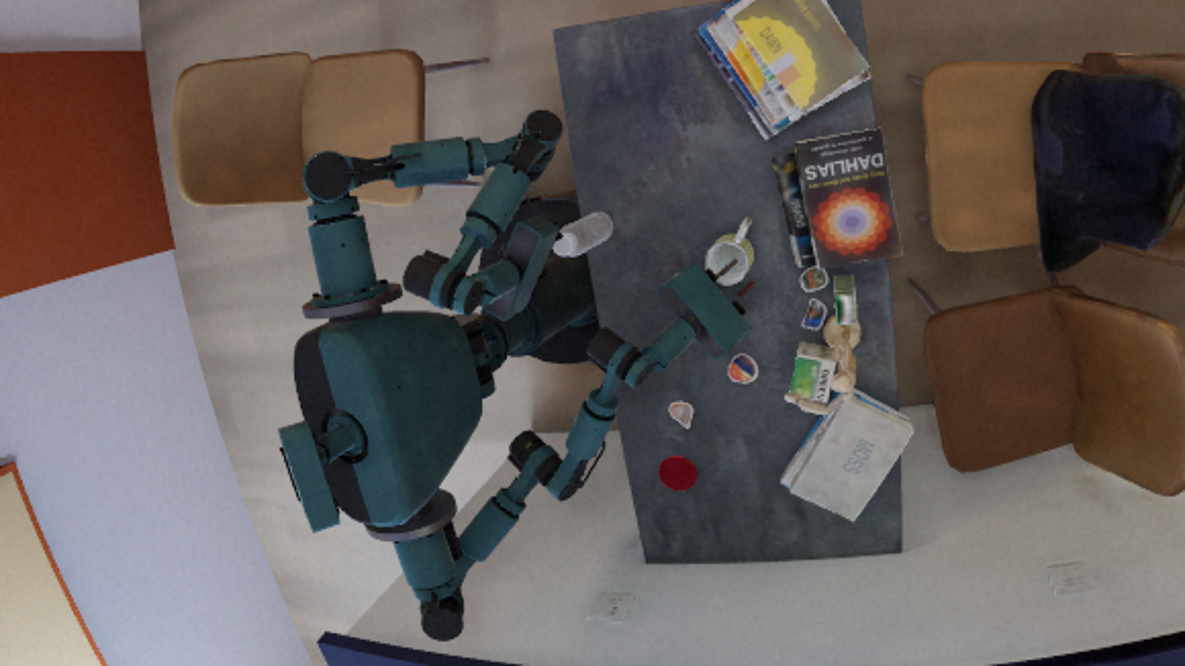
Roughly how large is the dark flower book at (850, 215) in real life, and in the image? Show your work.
Real size ~ 23.0 cm
Edge pixels: (837, 134), (858, 261)
Size in pixels = sqrt((858 - 837)**2 + (261 - 134)**2) = 129 px
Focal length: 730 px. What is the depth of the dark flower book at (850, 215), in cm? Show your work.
Distance = focal length * real size / size in pixels = 730 * 23.0 / 129 = 130.2 cm
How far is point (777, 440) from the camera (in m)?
1.44
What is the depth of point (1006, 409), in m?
1.59
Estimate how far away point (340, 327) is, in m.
1.00
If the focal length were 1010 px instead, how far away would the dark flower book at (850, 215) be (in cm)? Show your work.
Distance = focal length * real size / size in pixels = 1010 * 23.0 / 129 = 180.1 cm
